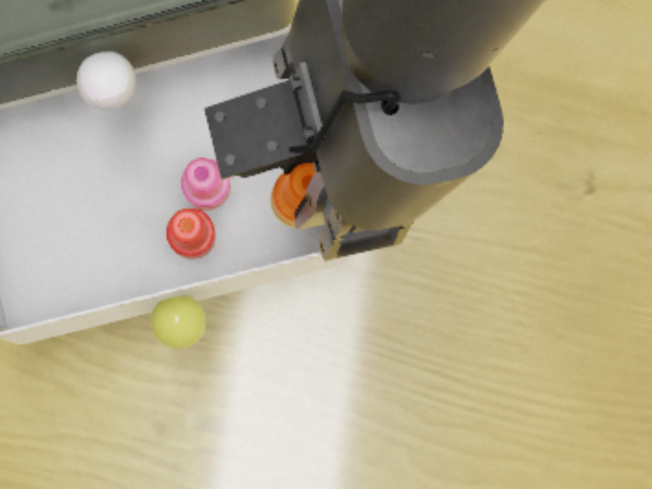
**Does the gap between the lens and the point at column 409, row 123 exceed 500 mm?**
No

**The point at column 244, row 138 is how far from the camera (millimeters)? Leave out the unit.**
500

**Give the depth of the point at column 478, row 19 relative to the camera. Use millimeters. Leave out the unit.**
351

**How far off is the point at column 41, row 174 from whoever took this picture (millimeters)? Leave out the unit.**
769

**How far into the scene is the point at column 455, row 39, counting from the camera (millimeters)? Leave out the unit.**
365

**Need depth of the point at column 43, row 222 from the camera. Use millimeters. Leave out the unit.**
765

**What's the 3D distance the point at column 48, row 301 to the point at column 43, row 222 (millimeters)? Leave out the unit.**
44

